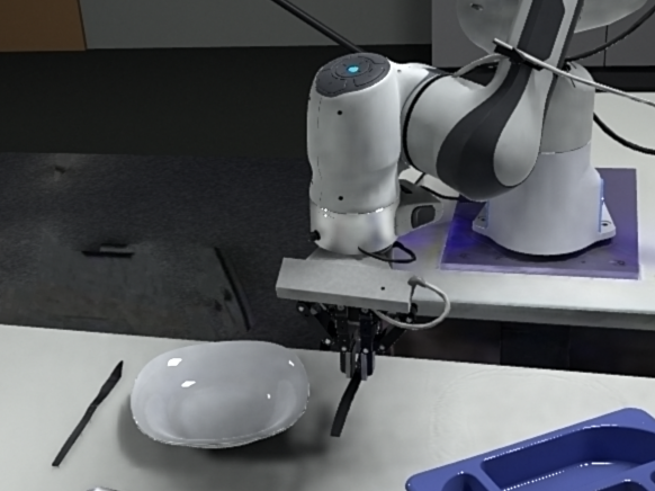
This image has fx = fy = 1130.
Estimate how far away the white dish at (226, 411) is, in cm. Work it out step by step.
Real size: about 21.1 cm
Edge pixels: (131, 394), (309, 394)
Apparent size = 309 - 131 = 178 px
Depth = focal length * real size / apparent size = 1130 * 21.1 / 178 = 133.9 cm
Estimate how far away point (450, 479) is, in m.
1.13
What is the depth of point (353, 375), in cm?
123.2
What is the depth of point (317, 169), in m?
1.07
